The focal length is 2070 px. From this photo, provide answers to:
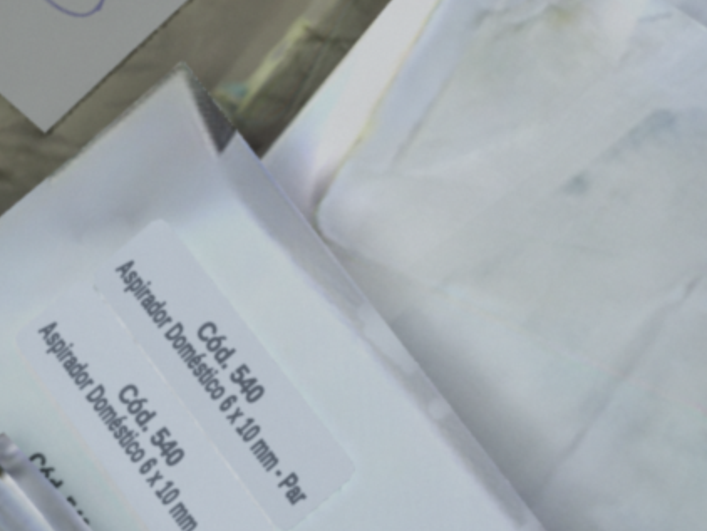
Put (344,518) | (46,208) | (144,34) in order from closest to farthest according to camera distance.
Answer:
(344,518) < (46,208) < (144,34)

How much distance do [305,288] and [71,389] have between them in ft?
0.110

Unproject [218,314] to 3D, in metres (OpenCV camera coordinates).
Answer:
(-0.017, 0.006, 0.268)

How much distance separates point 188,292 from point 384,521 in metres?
0.040

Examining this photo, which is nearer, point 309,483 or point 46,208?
point 309,483

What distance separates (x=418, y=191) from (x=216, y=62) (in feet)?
0.124

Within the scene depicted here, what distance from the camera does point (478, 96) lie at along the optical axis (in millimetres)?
288

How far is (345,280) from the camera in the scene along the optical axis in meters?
0.264

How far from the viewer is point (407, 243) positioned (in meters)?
0.282

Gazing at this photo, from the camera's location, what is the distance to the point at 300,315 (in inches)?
10.44

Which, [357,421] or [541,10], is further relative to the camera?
[541,10]

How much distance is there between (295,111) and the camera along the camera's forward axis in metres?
0.296

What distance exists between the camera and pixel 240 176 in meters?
0.272

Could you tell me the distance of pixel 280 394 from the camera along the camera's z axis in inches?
10.34

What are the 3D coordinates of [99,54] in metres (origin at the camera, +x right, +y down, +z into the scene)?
(-0.037, -0.031, 0.301)

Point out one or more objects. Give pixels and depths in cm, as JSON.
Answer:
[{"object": "white paper label sheet", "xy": [280, 461], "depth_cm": 26.1}]

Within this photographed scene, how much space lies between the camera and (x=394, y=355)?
26.0 cm

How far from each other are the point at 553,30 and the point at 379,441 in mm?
68
